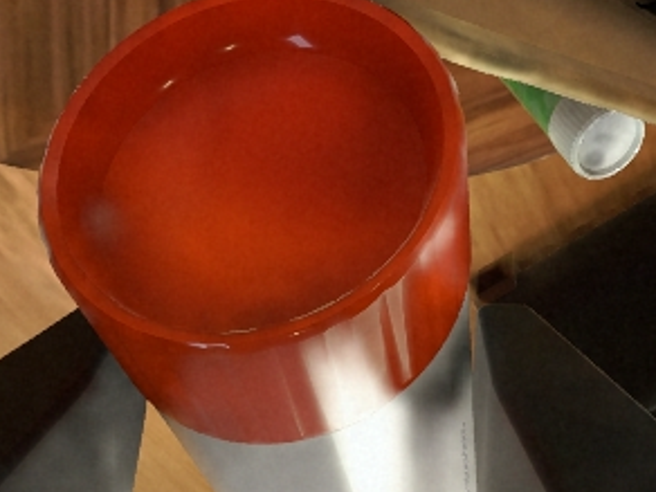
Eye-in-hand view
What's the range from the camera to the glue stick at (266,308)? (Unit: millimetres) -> 76 millimetres
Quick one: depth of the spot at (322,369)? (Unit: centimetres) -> 7.4 centimetres
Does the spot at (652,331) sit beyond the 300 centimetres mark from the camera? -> no
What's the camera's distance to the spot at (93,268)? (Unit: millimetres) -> 77 millimetres
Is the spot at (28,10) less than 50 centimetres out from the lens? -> yes
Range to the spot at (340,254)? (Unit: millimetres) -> 78 millimetres
